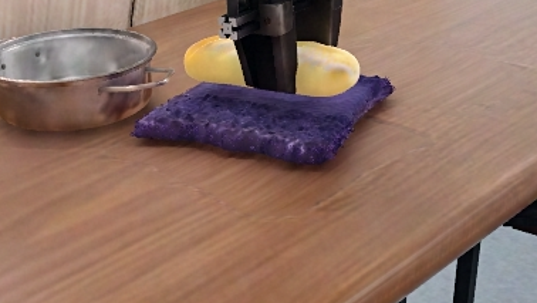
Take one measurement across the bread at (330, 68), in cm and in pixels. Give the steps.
True size ≈ 3.0 cm
Edge pixels: (297, 68), (359, 68)
Size in the image = 359 - 297 = 62 px
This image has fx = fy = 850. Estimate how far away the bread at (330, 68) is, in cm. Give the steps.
Depth = focal length · true size / size in the image = 850 · 3.0 / 62 = 41.1 cm
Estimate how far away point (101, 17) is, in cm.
62.4
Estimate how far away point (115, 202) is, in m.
0.385
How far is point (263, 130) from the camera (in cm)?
41.9
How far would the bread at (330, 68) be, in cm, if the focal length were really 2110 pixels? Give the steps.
Depth = focal length · true size / size in the image = 2110 · 3.0 / 62 = 102.1 cm
